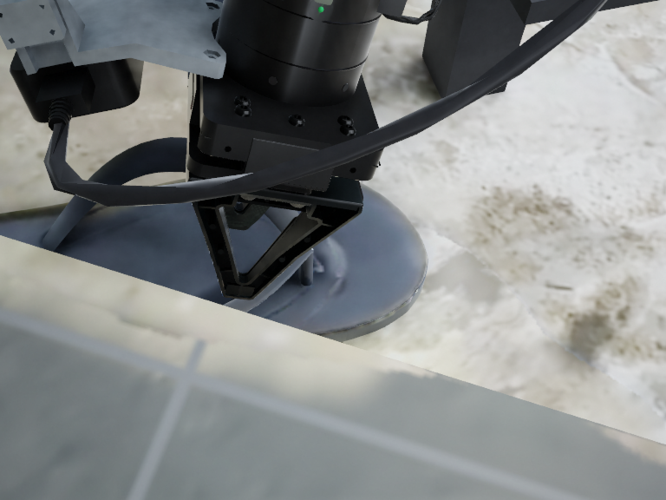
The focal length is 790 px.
Operator: Is point (231, 123) less than 0.6 m out from the lens?
A: Yes
B: No
Robot: A
Operator: How much farther off is point (50, 216) than point (144, 50)?
A: 0.162 m
B: 0.782 m
C: 0.356 m
D: 0.074 m
Robot: A
Operator: Which is nearest the camera out of point (62, 145) and point (182, 215)?
A: point (182, 215)
B: point (62, 145)
Robot: B
Operator: Along the camera's optical axis, how much farther is point (271, 301) than point (13, 23)?
A: 0.330 m
B: 0.154 m
C: 0.707 m
Robot: B
